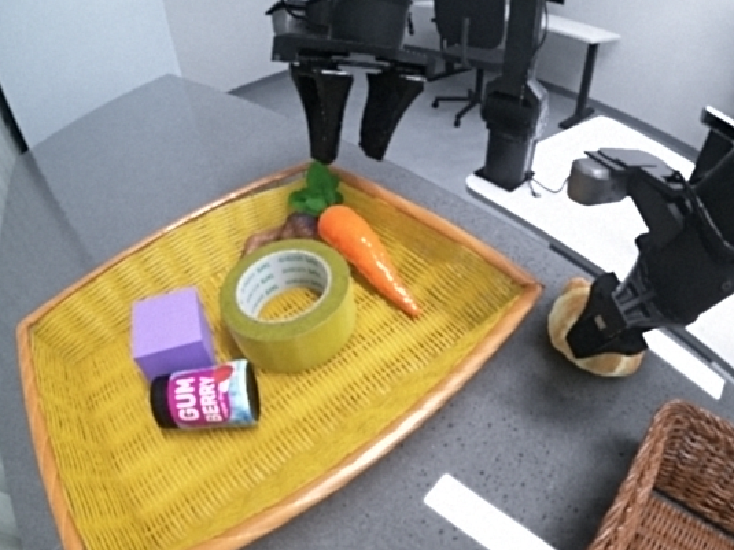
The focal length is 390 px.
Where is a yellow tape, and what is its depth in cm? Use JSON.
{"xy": [259, 346], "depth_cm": 27.4}
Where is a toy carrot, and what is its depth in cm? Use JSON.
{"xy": [320, 196], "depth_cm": 38.6}
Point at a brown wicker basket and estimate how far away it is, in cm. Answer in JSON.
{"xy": [613, 535], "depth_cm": 16.2}
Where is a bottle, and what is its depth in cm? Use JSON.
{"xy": [217, 394], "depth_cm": 24.0}
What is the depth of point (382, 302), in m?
0.34
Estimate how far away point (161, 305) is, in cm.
27.3
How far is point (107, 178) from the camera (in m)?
0.56
